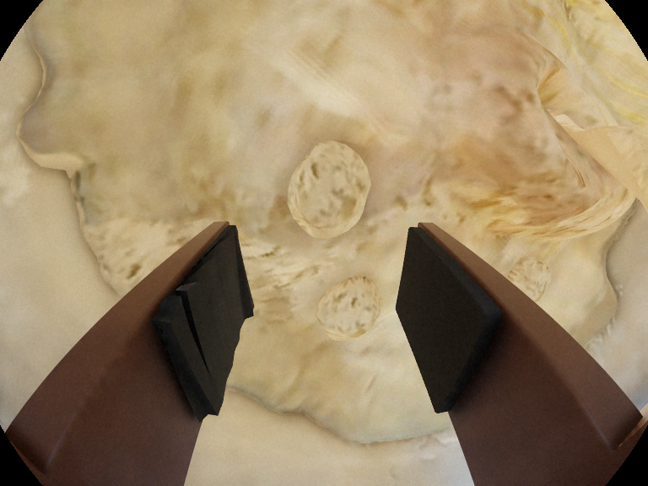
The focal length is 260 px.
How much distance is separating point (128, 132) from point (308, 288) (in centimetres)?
11.5

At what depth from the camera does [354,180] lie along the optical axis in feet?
0.284

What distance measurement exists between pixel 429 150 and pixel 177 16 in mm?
122

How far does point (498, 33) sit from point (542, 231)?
0.105 m

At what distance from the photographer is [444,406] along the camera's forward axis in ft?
0.120

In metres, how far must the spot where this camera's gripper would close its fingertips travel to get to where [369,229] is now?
0.058

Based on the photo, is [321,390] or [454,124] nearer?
[454,124]

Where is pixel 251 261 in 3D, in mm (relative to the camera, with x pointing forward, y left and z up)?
(121, 35, -9)

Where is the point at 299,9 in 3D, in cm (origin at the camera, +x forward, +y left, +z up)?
(6.8, 0.9, 8.7)

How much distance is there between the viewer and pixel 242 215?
0.349ft

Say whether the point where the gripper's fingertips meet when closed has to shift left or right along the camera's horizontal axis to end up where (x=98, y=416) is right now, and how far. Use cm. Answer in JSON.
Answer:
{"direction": "left", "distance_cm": 2.2}

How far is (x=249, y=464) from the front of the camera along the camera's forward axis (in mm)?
92

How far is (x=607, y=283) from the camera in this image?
0.332ft

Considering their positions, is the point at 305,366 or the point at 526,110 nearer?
the point at 526,110

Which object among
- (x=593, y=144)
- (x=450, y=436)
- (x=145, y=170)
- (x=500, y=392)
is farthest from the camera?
(x=450, y=436)

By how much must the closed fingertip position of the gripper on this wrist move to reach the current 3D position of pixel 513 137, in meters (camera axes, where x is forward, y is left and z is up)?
(0.006, -0.070, 0.046)

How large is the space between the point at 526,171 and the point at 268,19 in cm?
11.5

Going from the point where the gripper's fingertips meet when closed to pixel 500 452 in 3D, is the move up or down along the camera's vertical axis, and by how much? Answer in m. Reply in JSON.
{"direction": "down", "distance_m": 0.022}

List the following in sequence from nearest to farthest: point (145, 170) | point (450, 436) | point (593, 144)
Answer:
point (593, 144), point (145, 170), point (450, 436)

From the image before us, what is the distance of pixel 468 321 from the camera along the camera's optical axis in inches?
1.28

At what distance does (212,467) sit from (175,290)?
0.377 ft

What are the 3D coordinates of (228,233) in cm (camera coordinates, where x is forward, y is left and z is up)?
(5.4, 2.1, 0.2)

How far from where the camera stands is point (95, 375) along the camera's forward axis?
0.052ft

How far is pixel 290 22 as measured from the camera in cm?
7.0

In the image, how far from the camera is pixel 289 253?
0.388 feet

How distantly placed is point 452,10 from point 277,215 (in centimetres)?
12.7

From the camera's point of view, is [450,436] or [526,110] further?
[450,436]
